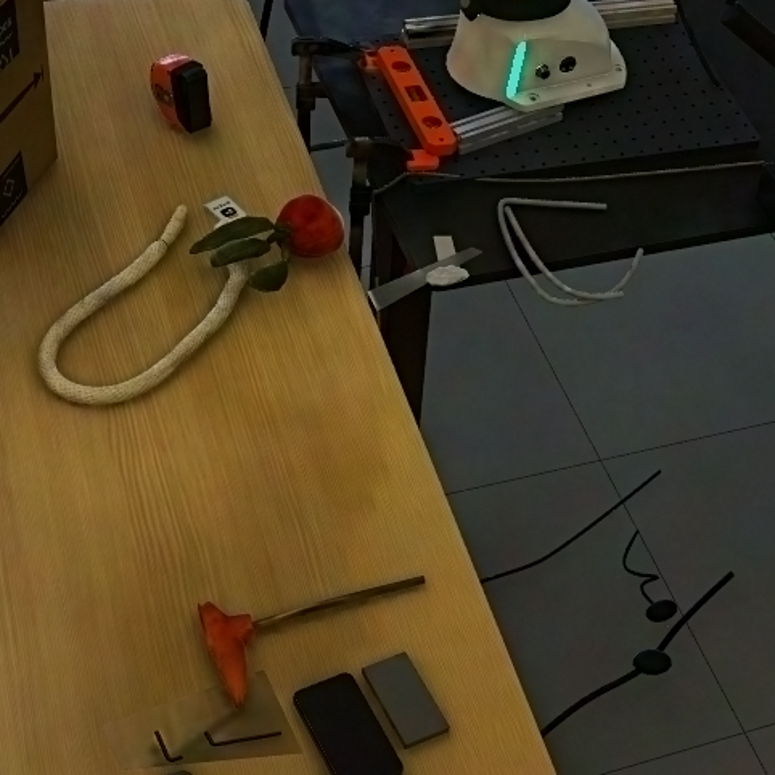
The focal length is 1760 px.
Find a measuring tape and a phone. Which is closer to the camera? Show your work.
Measuring tape: pixel (180, 103), depth ~ 208.4 cm
Phone: pixel (340, 717), depth ~ 154.0 cm
Depths: 154.0 < 208.4
Closer to the camera: phone
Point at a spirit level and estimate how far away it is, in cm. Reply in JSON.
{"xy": [442, 142], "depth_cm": 206.3}
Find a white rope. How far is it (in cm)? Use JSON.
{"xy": [52, 383], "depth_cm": 177.6}
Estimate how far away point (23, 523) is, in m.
1.660
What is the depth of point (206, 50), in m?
2.244
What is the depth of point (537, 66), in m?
2.122
